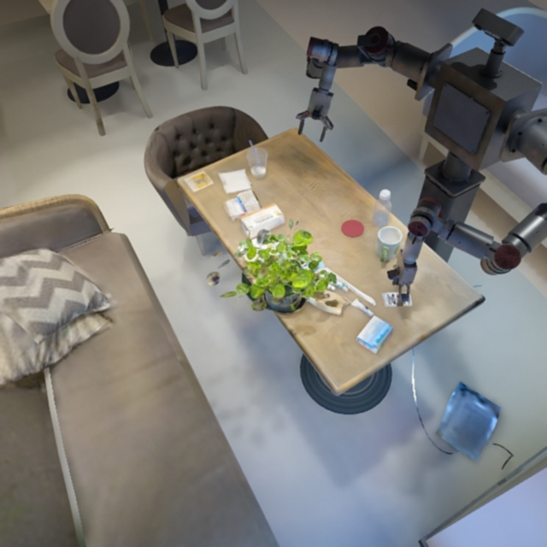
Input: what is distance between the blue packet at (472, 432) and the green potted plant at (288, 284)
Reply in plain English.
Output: The distance from the blue packet at (472, 432) to the green potted plant at (288, 284) is 113 cm.
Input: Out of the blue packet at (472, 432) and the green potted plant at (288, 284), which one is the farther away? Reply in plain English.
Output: Of the blue packet at (472, 432) and the green potted plant at (288, 284), the one with the larger depth is the blue packet.
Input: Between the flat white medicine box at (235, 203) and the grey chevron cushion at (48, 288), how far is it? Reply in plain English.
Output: The Euclidean distance from the grey chevron cushion at (48, 288) to the flat white medicine box at (235, 203) measures 79 cm.
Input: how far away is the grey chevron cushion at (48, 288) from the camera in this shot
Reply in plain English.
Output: From the viewpoint of this photo, the grey chevron cushion at (48, 288) is 177 cm away.
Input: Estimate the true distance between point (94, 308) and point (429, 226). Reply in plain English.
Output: Measured in 3D, the distance from point (94, 308) to point (429, 226) is 133 cm.
